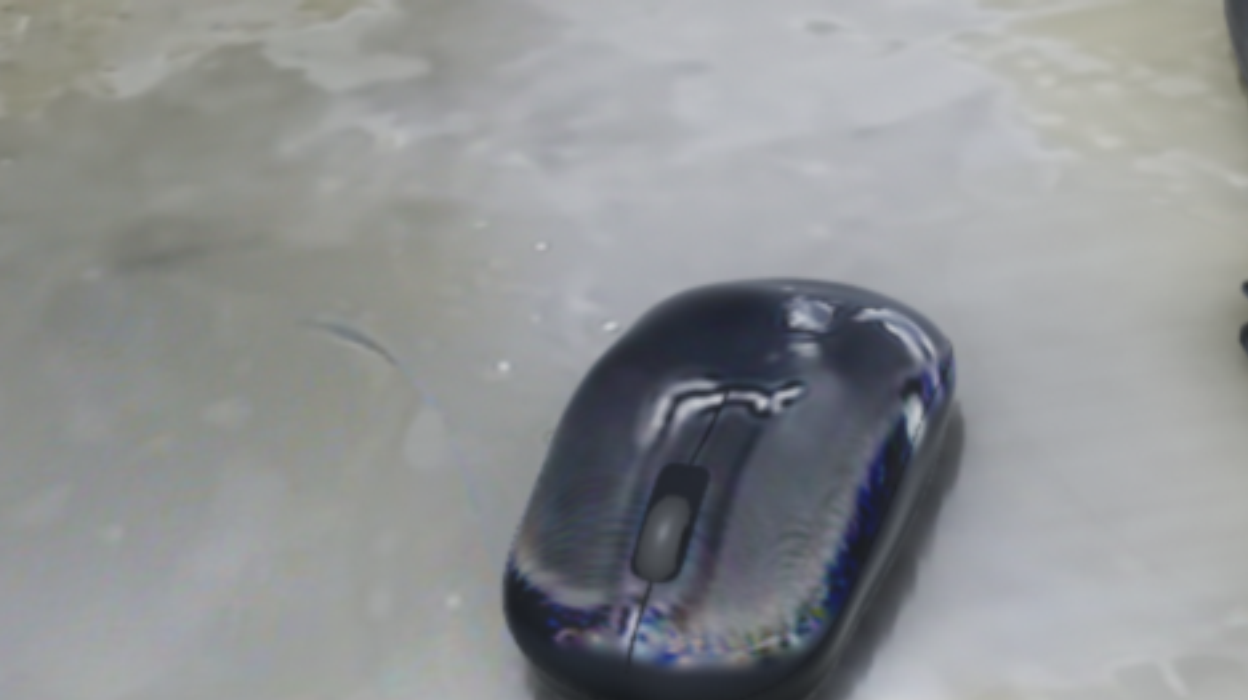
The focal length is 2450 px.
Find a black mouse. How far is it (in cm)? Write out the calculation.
Position in the image: (693, 499)
Opposite edges: (554, 430), (891, 565)
Apparent span = √((891 − 554)² + (565 − 430)²) = 363 px
Actual span ≈ 5.9 cm
Depth = focal length × actual span ÷ apparent span = 2450 × 5.9 ÷ 363 = 39.8 cm
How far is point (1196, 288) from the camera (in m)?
0.465
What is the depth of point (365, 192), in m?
0.511
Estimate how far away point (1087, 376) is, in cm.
44.8
